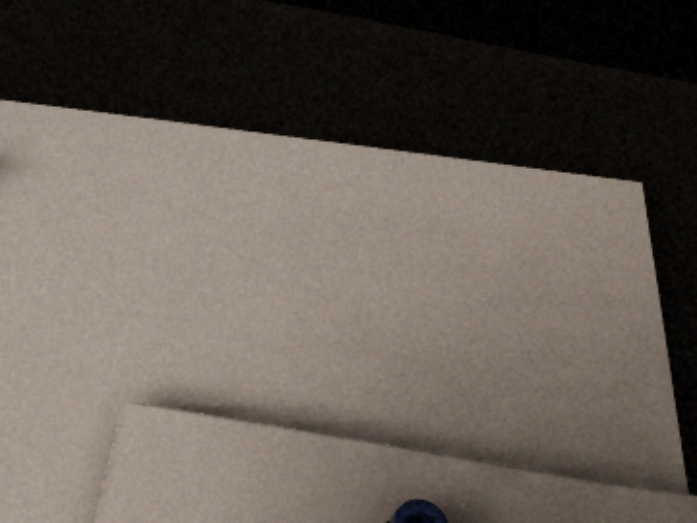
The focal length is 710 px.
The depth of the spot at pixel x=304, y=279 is 229 mm.
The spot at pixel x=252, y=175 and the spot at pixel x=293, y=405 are 85 mm apart.
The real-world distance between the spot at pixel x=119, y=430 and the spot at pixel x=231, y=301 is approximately 57 mm.
